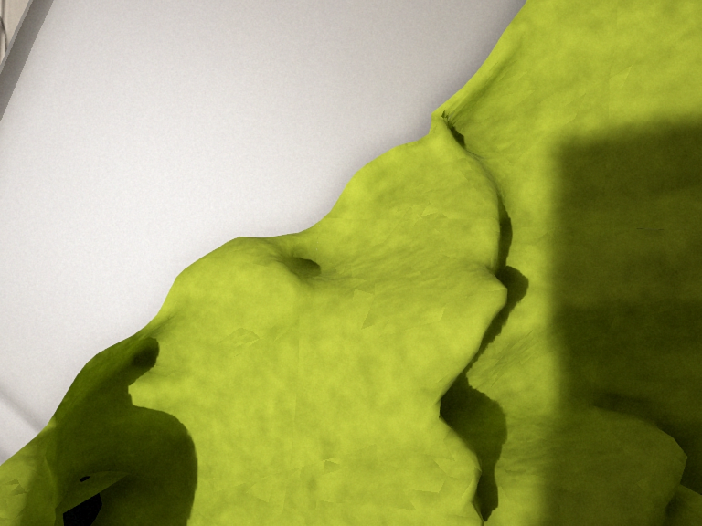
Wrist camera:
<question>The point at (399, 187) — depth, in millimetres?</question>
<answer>95mm</answer>
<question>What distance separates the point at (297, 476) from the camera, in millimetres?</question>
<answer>85mm</answer>
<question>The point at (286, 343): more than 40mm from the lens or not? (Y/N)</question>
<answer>Y</answer>
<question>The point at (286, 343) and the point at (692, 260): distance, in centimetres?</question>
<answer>4.9cm</answer>
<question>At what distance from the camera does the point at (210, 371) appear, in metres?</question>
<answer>0.095m</answer>
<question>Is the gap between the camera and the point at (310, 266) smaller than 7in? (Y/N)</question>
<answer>Y</answer>
